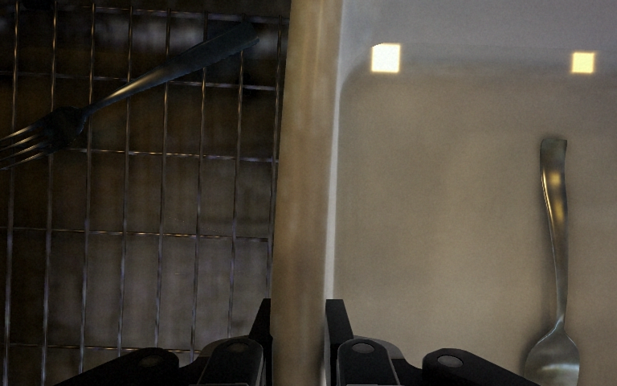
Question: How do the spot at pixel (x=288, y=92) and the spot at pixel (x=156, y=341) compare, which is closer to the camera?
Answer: The spot at pixel (x=288, y=92) is nearer.

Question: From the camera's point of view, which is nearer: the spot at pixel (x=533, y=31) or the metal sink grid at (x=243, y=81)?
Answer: The spot at pixel (x=533, y=31).

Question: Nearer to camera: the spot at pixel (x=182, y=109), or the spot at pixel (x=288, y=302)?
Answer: The spot at pixel (x=288, y=302) is the nearer one.

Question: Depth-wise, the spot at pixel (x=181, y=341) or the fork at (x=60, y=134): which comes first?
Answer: The nearer one is the fork at (x=60, y=134).

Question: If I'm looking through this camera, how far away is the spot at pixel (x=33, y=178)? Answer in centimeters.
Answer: That's 29.5 cm.

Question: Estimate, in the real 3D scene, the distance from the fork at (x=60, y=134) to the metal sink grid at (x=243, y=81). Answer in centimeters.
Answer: ~13.5 cm

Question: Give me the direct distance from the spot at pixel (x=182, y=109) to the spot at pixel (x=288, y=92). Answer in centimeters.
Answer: Somewhere around 22.4 cm.

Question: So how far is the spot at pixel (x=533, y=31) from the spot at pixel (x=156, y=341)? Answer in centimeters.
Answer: Close to 32.4 cm.

